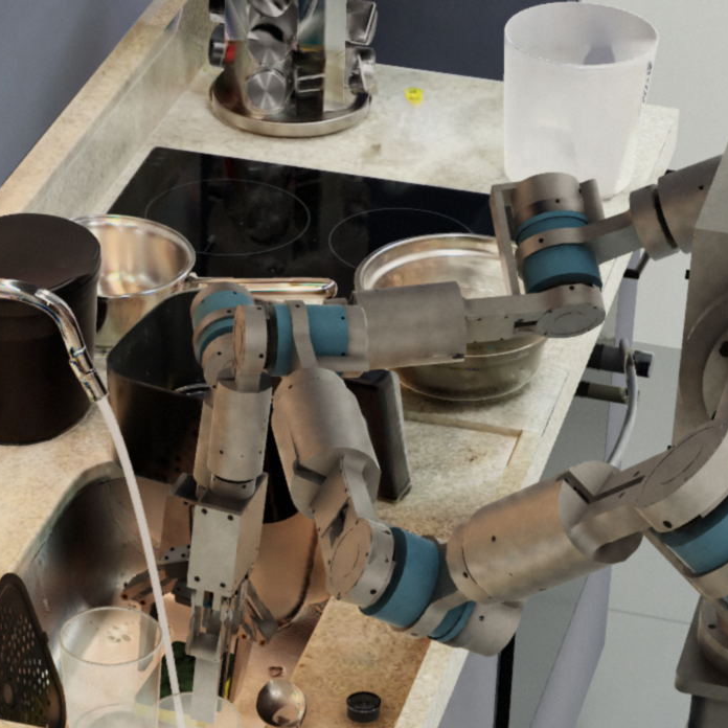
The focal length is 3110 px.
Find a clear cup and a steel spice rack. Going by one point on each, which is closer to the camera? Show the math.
Clear cup: at (129, 638), depth ≈ 255.5 cm
Steel spice rack: at (323, 87), depth ≈ 355.1 cm
Comparison: 255.5 < 355.1
Closer: clear cup
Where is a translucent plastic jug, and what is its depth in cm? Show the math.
Position in the image: (550, 49)
Edges: (504, 82), (644, 109)
Span in the image = √((644 - 504)² + (109 - 82)²) = 143 px
True span ≈ 15.6 cm
Distance from the camera = focal length × true span / span in the image = 3110 × 15.6 / 143 = 339.3 cm
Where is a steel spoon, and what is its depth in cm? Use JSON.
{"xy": [283, 701], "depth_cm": 266.1}
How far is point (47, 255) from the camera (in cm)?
297.6
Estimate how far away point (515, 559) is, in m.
2.171
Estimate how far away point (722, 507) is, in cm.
203.2
